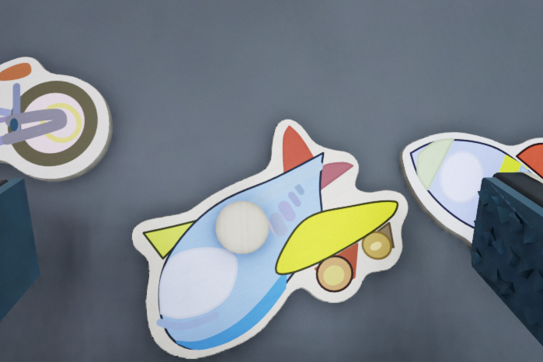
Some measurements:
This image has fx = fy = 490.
how far ahead of the gripper tips is the spot at pixel (475, 282) along its axis

Around 3.3 centimetres to go.

Are my finger tips less than 5 centimetres off from the spot at pixel (491, 349)? True or false?

false

which way to nudge the arm for the spot at pixel (149, 196), left or right

Left!

How much lateral travel brings the tool tip in line with the spot at pixel (475, 282)?

Looks like 6.1 centimetres right.

